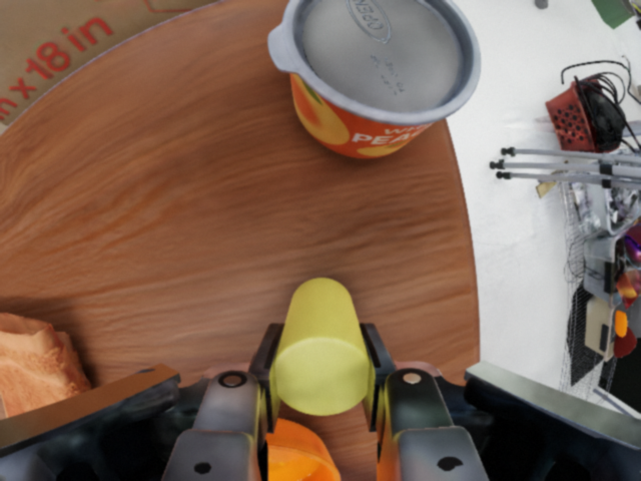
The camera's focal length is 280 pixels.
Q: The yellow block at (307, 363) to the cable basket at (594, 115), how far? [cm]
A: 125.4
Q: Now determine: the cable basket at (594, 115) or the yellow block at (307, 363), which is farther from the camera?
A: cable basket
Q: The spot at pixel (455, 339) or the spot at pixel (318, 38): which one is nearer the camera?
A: spot at pixel (318, 38)
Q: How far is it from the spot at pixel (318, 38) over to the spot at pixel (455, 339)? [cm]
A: 15.6
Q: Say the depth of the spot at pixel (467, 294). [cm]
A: 13.7
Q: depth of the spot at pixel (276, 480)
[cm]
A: 14.2
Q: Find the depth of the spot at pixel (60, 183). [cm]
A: 12.2
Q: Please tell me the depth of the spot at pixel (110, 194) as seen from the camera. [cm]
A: 12.4
